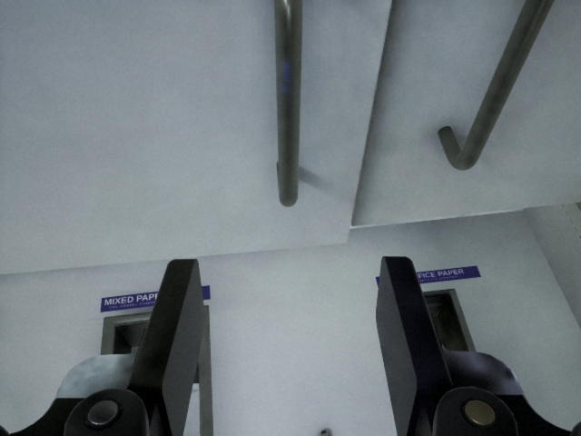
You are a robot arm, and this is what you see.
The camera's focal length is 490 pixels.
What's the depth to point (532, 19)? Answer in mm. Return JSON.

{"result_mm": 154}

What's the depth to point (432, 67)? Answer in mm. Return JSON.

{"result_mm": 202}

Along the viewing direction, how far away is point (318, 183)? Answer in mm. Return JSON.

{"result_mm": 239}

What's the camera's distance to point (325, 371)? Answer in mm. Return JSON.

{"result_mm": 723}

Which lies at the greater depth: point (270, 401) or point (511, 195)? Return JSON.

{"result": "point (270, 401)"}

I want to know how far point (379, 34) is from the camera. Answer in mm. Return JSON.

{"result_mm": 173}

